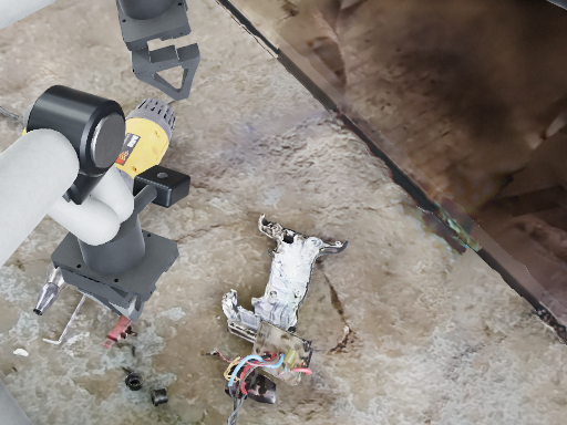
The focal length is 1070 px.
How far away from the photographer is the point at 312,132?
125.4 cm

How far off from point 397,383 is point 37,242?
0.414 meters

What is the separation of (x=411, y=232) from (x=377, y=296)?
94 mm

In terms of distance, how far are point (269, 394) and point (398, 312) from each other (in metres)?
0.166

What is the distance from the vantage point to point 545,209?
115.6cm

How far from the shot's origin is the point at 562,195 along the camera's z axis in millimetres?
1166

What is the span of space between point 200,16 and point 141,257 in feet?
1.721

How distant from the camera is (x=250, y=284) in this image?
1.105m

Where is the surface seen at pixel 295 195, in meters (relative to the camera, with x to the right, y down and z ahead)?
(0.013, -0.019, 1.188)

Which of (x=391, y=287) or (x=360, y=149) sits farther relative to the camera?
(x=360, y=149)

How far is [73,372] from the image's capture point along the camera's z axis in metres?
1.037

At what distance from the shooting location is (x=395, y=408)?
3.290ft

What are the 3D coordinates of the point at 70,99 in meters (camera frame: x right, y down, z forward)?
(-0.168, -0.090, 0.848)

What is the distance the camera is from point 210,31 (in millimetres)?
1383

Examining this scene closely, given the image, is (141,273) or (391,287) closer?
(141,273)

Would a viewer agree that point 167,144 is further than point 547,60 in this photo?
No

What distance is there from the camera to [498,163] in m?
1.203
